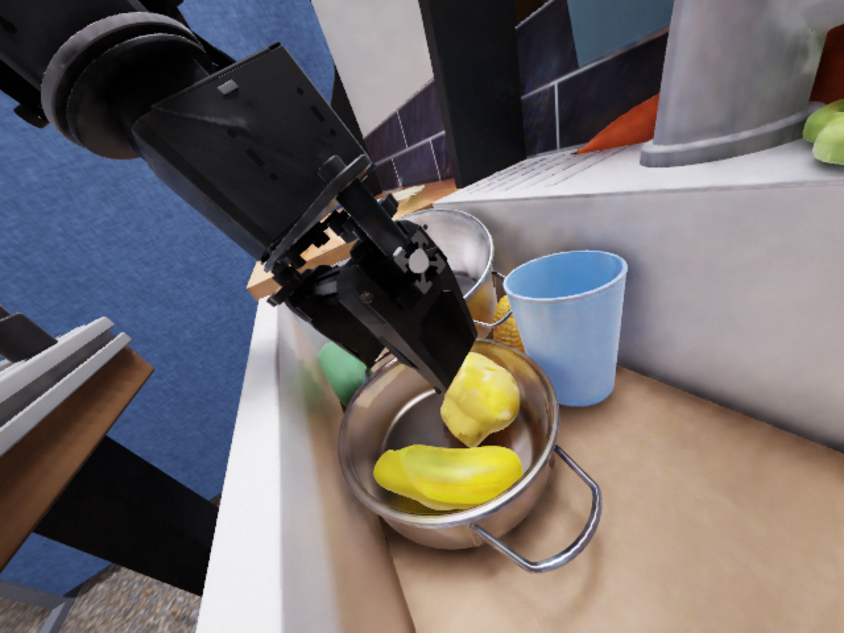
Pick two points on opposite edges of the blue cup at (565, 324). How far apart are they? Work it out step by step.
True size ≈ 7.6 cm
Endpoints: (565, 252), (565, 404)
Size in pixels = 404 − 252 = 152 px
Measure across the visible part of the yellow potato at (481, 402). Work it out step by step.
True size ≈ 3.8 cm
Endpoints: (460, 440), (501, 368)
Size in pixels = √((501 − 460)² + (440 − 368)²) = 83 px
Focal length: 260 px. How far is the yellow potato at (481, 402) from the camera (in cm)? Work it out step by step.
Distance = focal length × true size ÷ size in pixels = 260 × 3.8 ÷ 83 = 11.9 cm
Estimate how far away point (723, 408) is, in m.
0.109
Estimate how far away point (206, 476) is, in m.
0.644
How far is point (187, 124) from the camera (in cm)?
6.1
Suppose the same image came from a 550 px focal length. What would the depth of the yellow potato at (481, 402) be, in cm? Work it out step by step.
Distance = focal length × true size ÷ size in pixels = 550 × 3.8 ÷ 83 = 25.2 cm
